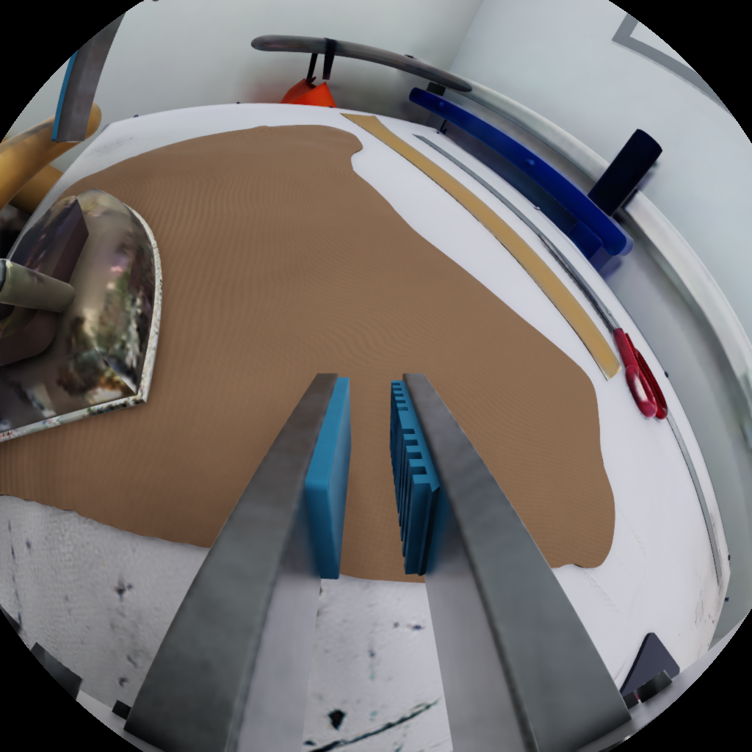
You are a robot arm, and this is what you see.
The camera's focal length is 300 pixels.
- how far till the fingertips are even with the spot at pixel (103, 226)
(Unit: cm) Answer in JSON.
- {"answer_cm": 5.7}
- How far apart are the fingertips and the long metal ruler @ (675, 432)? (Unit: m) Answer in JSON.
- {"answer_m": 0.422}
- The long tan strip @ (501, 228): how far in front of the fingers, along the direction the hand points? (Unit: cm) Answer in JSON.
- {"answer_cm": 28.4}
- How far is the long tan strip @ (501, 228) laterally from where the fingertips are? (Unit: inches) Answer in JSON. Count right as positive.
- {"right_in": 6.5}
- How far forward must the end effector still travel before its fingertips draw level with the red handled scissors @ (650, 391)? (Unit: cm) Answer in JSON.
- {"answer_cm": 14.2}
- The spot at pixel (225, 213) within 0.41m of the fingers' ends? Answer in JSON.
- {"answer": true}
